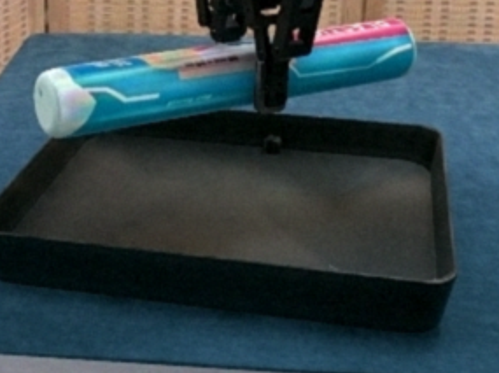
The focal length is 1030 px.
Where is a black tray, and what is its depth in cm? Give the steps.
Location: (345, 233)
Opposite edges: (8, 183), (453, 233)
Apparent span = √((453 − 8)² + (233 − 183)²) = 448 px
Actual span ≈ 30.9 cm
Distance = focal length × actual span ÷ apparent span = 1030 × 30.9 ÷ 448 = 71.0 cm
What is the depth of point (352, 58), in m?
0.739
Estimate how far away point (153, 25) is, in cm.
163.7
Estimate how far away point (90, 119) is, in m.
0.657
